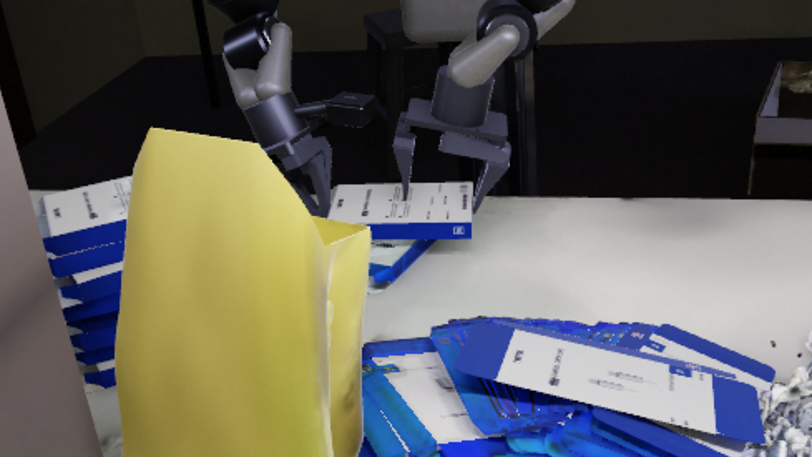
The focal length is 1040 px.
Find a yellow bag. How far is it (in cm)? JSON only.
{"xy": [246, 268], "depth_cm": 60.0}
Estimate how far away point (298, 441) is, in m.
0.624
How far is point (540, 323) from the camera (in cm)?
88.5
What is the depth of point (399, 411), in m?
0.755
